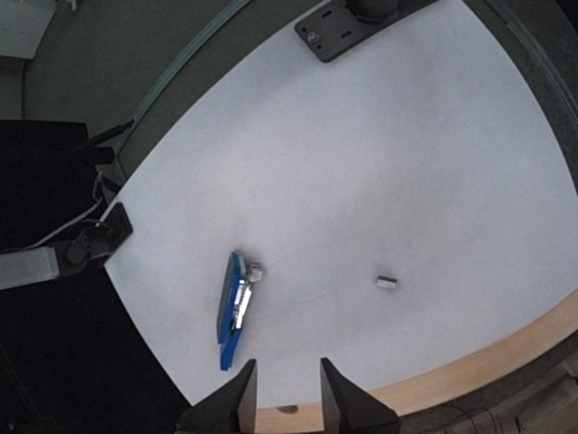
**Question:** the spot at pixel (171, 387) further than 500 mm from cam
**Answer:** Yes

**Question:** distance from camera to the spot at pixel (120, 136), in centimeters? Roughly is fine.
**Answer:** Maybe 131 cm.

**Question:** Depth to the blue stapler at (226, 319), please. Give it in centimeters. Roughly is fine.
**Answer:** Somewhere near 31 cm.

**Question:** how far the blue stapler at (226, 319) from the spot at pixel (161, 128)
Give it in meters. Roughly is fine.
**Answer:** roughly 1.22 m

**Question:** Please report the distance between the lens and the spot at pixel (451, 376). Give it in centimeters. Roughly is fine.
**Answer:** Somewhere near 29 cm.

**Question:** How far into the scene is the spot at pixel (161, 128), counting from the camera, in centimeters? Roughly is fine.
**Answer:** Maybe 120 cm.

